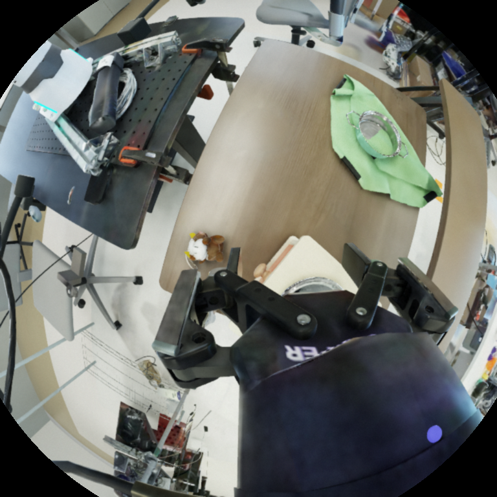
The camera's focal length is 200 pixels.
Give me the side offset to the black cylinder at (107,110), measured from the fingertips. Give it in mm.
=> Left by 281 millimeters.
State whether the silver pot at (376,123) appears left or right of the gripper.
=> Right.
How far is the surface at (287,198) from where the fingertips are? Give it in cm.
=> 17.7 centimeters.
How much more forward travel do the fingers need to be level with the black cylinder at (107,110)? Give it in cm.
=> 13.9 centimeters.
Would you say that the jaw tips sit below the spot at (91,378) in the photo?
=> No.
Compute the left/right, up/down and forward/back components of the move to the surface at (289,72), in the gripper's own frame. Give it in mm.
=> Right by 43 millimeters, up by 285 millimeters and forward by 275 millimeters.
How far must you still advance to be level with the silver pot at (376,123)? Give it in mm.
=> 221 millimeters.
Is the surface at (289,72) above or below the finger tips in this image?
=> Above.
